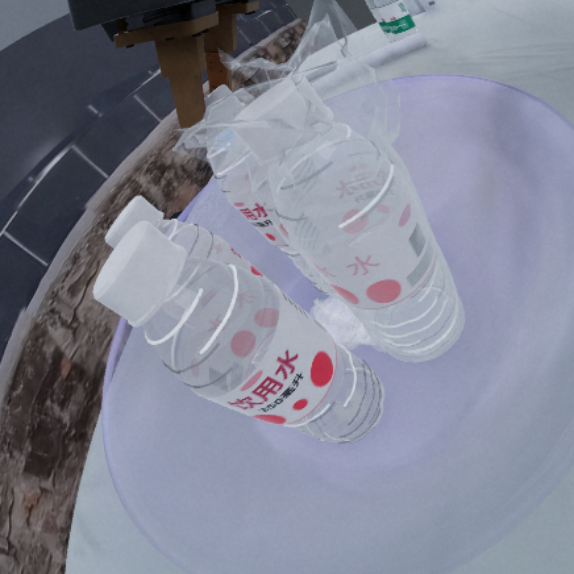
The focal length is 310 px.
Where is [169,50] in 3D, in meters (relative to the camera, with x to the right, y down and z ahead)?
(-0.056, -0.106, 0.107)

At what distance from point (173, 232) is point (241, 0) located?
13.7cm

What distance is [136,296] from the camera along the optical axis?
0.305 ft

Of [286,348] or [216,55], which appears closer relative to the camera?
[286,348]

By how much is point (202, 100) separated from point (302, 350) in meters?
0.129

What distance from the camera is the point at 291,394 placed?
0.410ft

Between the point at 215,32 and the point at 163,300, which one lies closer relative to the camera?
the point at 163,300

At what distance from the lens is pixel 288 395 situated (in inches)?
4.91

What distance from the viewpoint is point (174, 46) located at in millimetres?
105

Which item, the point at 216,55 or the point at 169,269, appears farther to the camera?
the point at 216,55

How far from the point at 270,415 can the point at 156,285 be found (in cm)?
7.6

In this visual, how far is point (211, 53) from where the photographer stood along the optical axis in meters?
0.143

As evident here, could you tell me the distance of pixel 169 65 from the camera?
11.4 centimetres

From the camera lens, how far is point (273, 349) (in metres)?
0.114

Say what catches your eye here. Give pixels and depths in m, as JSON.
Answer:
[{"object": "small clear water bottle", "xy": [260, 371], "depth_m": 0.112}, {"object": "green-capped water bottle", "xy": [400, 15], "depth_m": 0.503}]

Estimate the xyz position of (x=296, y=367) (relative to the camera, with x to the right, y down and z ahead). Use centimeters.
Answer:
(0.4, 3.2, 12.3)

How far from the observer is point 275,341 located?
115 millimetres
